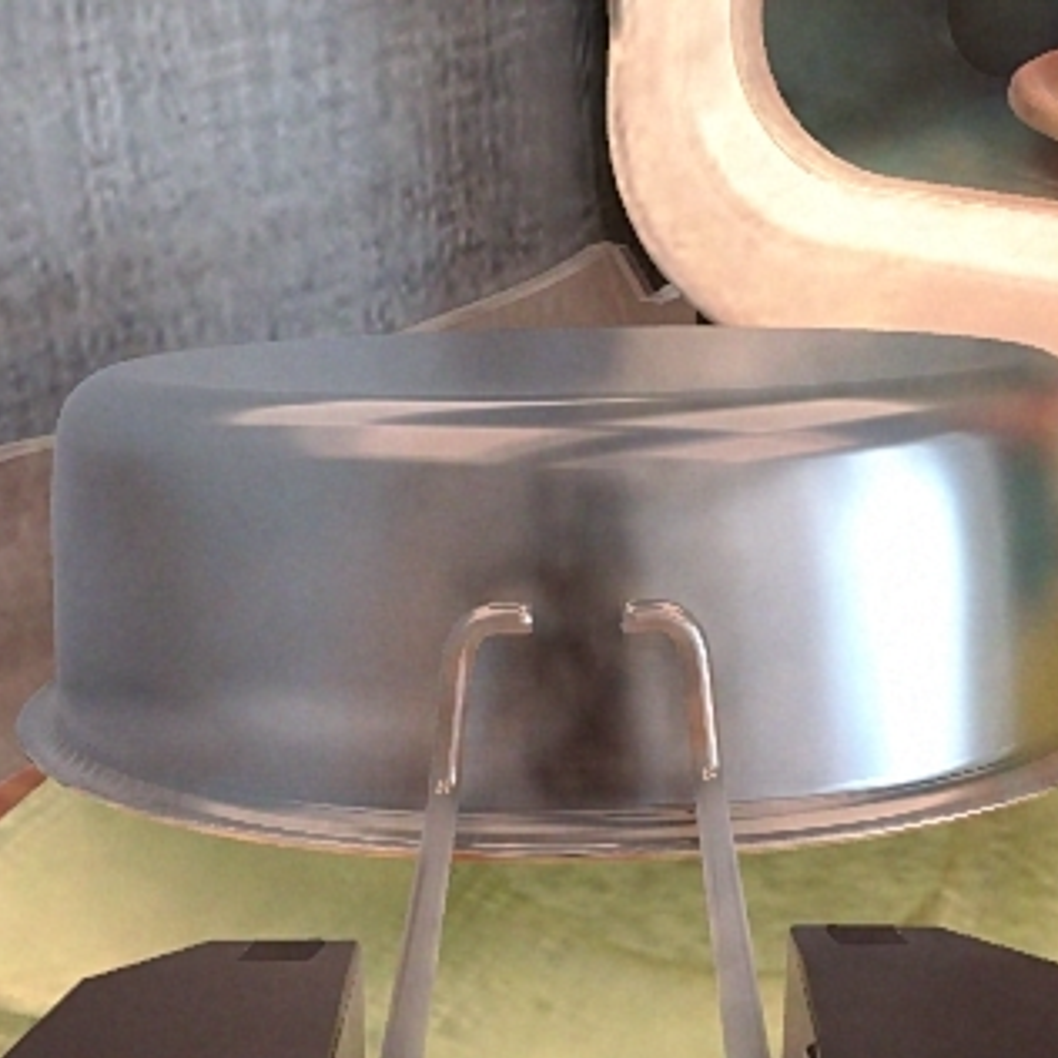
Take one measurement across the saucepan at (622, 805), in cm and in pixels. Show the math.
True size ≈ 6.5 cm
Endpoints: (107, 805), (1017, 805)
Apparent size = 1017 - 107 = 910 px
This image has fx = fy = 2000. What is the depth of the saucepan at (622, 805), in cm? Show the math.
Distance from the camera = focal length * true size / apparent size = 2000 * 6.5 / 910 = 14.3 cm
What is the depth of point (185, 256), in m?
0.239
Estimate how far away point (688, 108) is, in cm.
29.9
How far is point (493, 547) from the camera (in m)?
0.132
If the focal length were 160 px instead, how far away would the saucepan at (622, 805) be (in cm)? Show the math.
Distance from the camera = focal length * true size / apparent size = 160 * 6.5 / 910 = 1.1 cm
